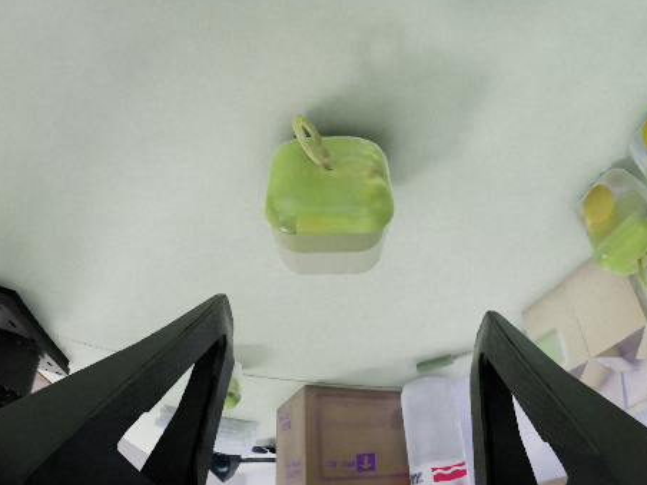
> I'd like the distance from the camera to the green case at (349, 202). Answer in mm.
Approximately 114 millimetres.
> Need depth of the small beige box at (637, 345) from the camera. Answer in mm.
It's roughly 184 millimetres from the lens.
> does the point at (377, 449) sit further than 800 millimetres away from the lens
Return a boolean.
false
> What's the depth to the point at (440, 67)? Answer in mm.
The depth is 117 millimetres.
